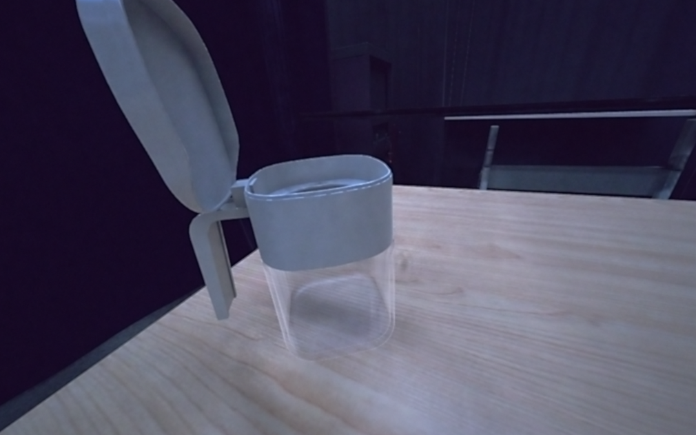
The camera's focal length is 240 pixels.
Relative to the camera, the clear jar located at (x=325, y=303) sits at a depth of 11.9 centimetres.
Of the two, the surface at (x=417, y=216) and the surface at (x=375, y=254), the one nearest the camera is the surface at (x=375, y=254).
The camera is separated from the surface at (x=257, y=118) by 133.2 centimetres.
